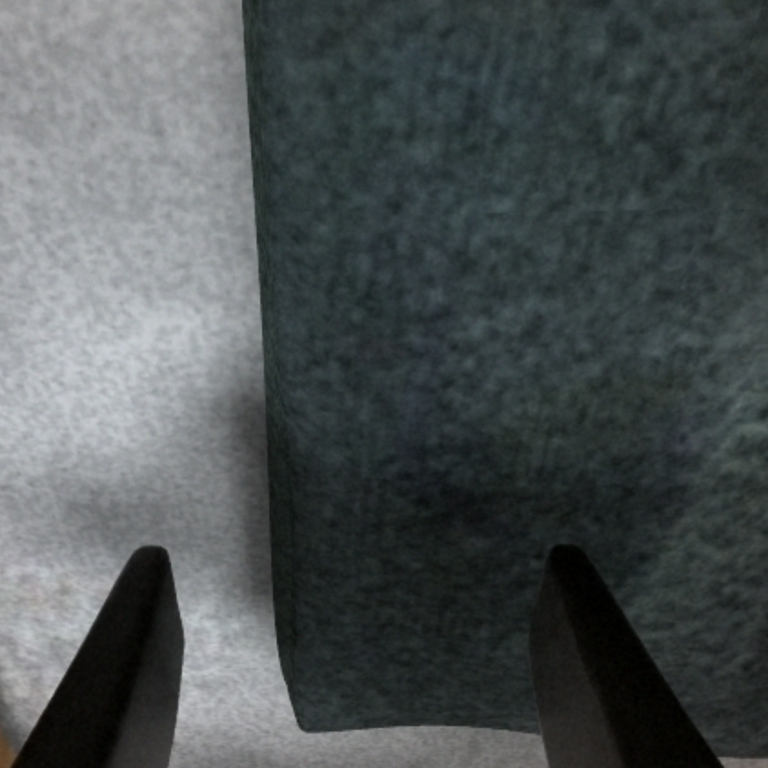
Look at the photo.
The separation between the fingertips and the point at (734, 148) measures 2.7 in.
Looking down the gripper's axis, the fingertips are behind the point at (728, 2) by 0.7 in.
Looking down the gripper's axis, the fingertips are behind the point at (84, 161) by 1.4 in.
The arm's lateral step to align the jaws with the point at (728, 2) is 1.3 in right.
